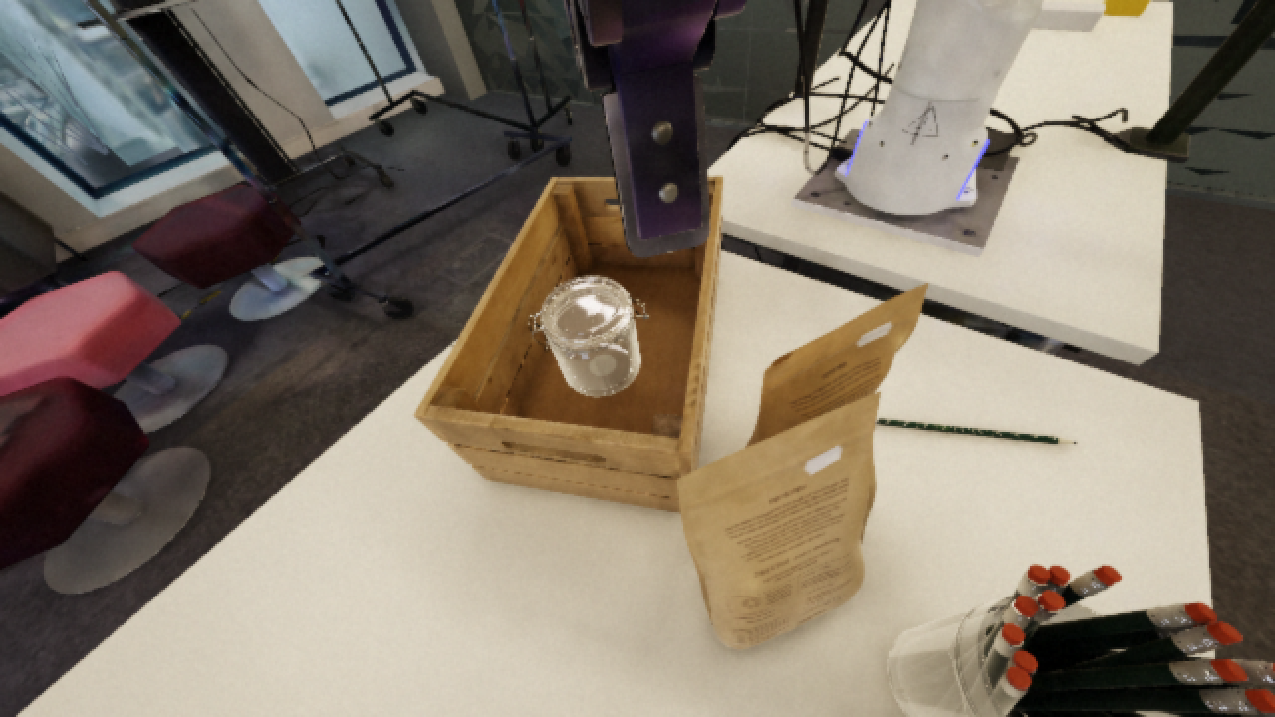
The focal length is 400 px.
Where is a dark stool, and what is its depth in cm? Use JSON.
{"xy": [52, 494], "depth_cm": 97.3}
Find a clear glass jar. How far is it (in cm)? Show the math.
Location: (576, 307)
Opposite edges: (553, 290), (637, 374)
Size in the image = sqrt((637 - 553)^2 + (374 - 290)^2) = 119 px
Actual size: about 13.1 cm
Distance from the camera = focal length * actual size / size in the image = 400 * 13.1 / 119 = 44.0 cm
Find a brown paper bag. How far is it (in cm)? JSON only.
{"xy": [803, 508], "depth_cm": 24.3}
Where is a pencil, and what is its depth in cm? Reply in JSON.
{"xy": [1210, 704], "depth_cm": 15.6}
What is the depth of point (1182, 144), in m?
0.60
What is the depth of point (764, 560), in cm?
24.7
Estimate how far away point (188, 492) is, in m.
1.30
